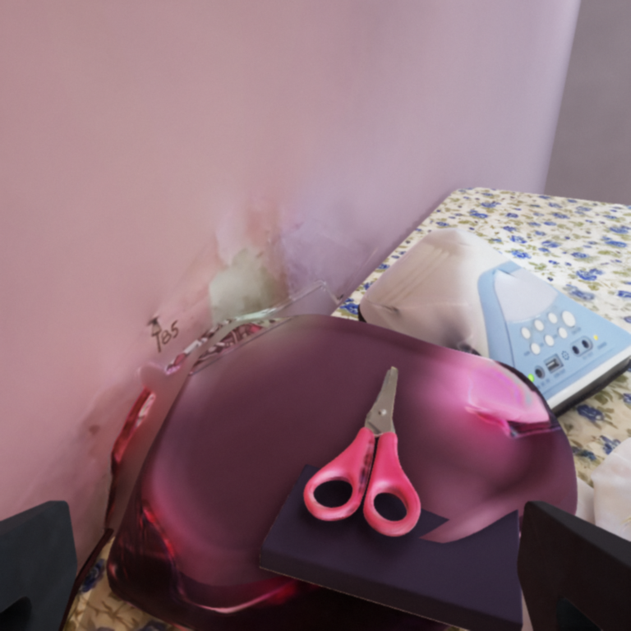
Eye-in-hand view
**Question:** I want to know how far the red handled scissors at (347, 462) is from the camera. Answer in a sentence.
**Answer:** The scene depth at the red handled scissors at (347, 462) is 28.7 centimeters.

**Question:** Pixel (476, 283) is how far from the camera? Tell me briefly.
**Answer:** The distance from the camera to pixel (476, 283) is 49.5 centimeters.

**Question:** Estimate, in the real 3D scene, the distance from the red handled scissors at (347, 462) to pixel (476, 283). Answer in a sentence.
**Answer:** The distance of the red handled scissors at (347, 462) from pixel (476, 283) is about 26.3 centimeters.

